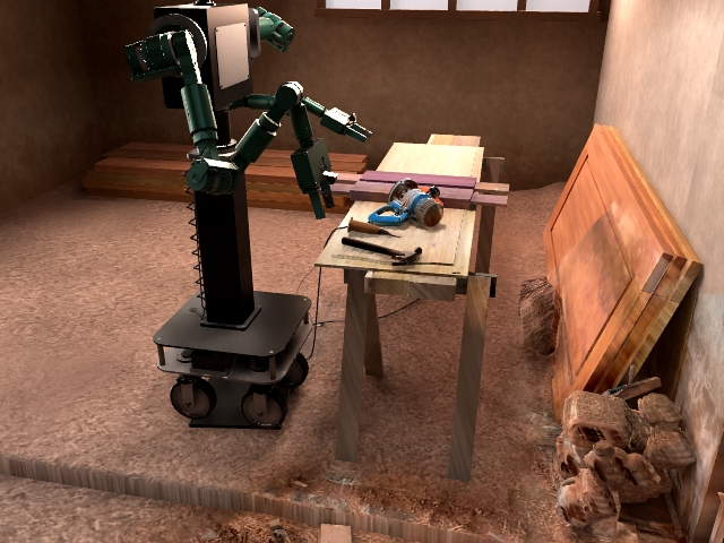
Need depth of the orange panel door near column 582, row 244 from the camera. Answer in a sentence.
Answer:
From the look of it, the orange panel door near column 582, row 244 is 3.15m from the camera.
What depth would a depth sensor at the camera report for the lumpy brown clutter near column 628, row 471? Answer in a sentence.
Answer:
Looking through the camera, the lumpy brown clutter near column 628, row 471 is about 1.86m away.
Quick one: depth of the leaning panel door near column 606, row 378? Answer in a sentence.
Answer:
The image puts the leaning panel door near column 606, row 378 at a depth of 2.30m.
Range to the purple board near column 464, row 195? Answer in a sentence.
Answer:
From the lens, the purple board near column 464, row 195 is about 2.62m away.
Which is at less depth: the spot at column 610, row 445 or the spot at column 445, row 178? Answer in a sentence.
Answer:
Of the spot at column 610, row 445 and the spot at column 445, row 178, the lower depth value goes to the spot at column 610, row 445.
The wooden handled chisel near column 368, row 230 further away than the spot at column 656, row 39?
Answer:
no
